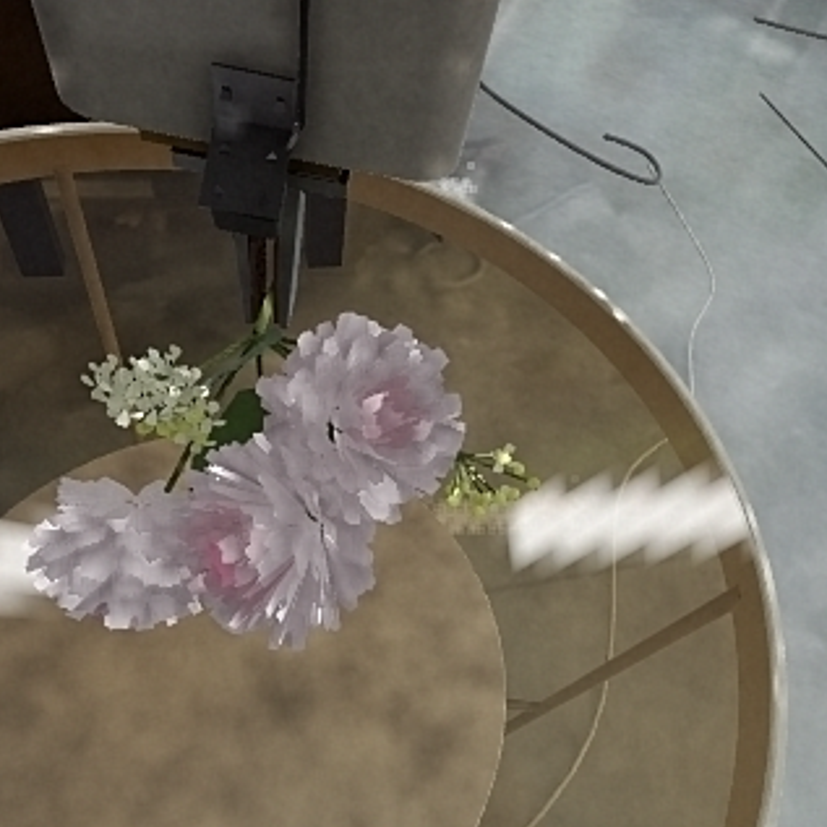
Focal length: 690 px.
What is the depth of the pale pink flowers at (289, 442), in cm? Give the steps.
Real size ≈ 14.3 cm
Endpoints: (60, 605), (427, 345)
Size in the image = √((427 - 60)² + (605 - 345)²) = 450 px
Depth = focal length × real size / size in the image = 690 × 14.3 / 450 = 21.9 cm
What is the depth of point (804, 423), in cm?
112.4
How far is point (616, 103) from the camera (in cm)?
162.5
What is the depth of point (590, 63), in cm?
171.5
